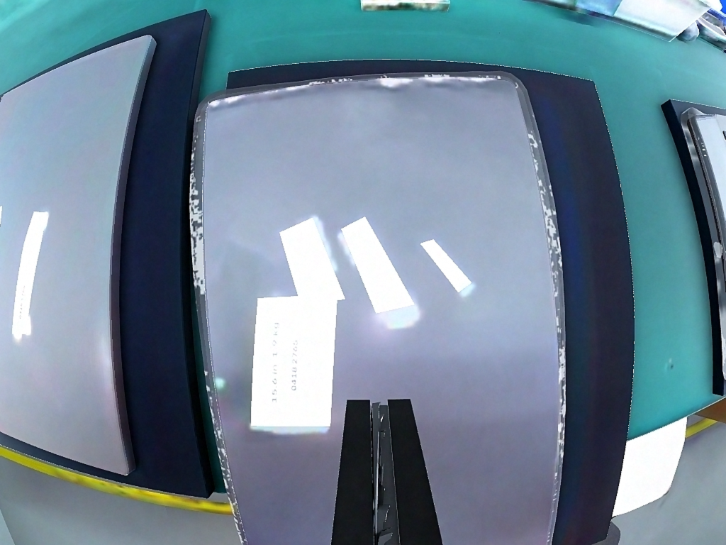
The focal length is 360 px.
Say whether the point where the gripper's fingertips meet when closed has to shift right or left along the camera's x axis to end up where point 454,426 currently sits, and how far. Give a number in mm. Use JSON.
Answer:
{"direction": "right", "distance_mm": 51}

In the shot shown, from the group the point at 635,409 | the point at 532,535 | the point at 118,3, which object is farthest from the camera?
the point at 118,3

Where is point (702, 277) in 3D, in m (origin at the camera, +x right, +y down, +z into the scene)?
(0.335, 0.005, 0.244)

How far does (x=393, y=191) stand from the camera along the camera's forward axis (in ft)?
0.697

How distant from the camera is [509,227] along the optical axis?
0.692 ft

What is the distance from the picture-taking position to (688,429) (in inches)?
37.36

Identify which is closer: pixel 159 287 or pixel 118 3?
pixel 159 287

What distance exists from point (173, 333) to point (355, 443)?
0.642ft

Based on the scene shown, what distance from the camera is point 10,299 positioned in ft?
0.701

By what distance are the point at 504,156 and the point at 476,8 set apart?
177mm

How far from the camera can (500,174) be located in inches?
8.41

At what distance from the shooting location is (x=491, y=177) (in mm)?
213

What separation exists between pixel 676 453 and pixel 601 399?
2.010 feet

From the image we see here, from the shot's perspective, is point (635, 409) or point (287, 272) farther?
point (635, 409)

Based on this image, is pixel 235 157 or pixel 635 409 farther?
pixel 635 409

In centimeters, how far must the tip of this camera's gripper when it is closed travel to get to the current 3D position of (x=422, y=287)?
12.0

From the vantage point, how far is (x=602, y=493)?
215 mm

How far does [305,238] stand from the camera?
0.210 meters

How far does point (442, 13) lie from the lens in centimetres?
26.2

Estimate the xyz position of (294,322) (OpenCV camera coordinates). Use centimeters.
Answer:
(-4.0, 2.9, 20.6)

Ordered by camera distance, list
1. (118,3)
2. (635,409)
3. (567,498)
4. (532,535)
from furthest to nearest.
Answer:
(118,3) → (635,409) → (567,498) → (532,535)

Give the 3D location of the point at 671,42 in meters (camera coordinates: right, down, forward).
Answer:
(0.384, -0.287, 0.266)

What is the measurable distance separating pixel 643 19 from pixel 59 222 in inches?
23.94

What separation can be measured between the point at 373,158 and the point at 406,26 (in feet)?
0.500

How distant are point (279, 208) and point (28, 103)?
1.067 feet

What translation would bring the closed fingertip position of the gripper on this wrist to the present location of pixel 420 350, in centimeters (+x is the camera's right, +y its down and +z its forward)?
(2.9, -0.4, 10.6)

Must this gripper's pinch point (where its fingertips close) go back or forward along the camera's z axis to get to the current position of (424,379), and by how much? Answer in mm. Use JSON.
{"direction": "forward", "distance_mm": 105}
